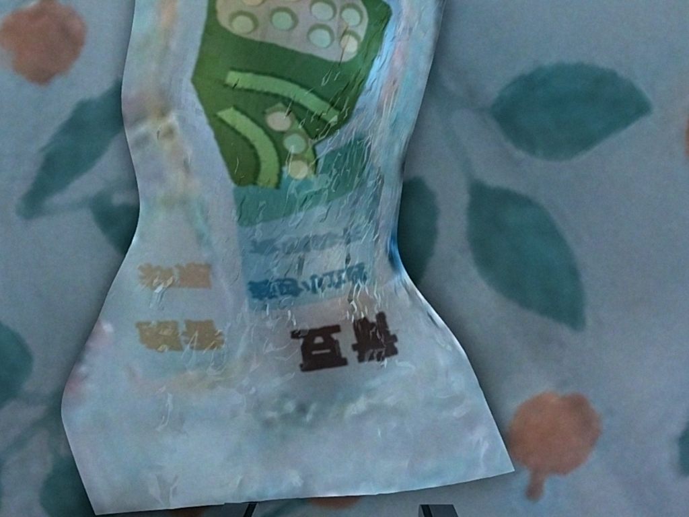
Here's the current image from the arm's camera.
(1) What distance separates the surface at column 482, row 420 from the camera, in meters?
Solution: 0.195
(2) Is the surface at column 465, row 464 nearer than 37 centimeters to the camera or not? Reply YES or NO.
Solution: YES.
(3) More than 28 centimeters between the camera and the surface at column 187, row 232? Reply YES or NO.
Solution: NO.
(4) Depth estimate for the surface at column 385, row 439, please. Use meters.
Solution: 0.192
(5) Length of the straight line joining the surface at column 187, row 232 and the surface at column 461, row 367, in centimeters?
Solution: 8.3
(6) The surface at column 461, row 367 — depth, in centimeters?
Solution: 19.5
